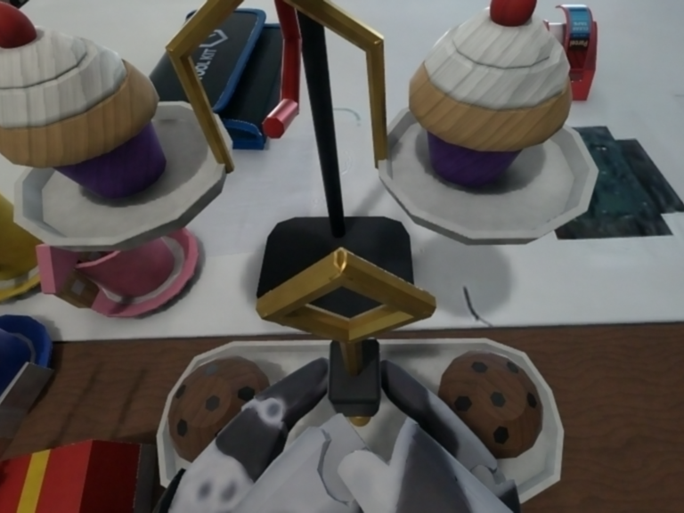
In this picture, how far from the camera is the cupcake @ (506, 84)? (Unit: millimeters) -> around 81 mm
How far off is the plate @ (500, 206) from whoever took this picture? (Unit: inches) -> around 4.3 in
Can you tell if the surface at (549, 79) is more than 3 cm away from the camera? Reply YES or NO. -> YES
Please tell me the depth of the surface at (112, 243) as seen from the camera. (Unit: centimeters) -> around 10.9 cm
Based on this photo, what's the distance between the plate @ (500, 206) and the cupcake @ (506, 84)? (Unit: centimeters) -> around 4.1 cm
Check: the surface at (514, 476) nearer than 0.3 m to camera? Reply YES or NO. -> YES
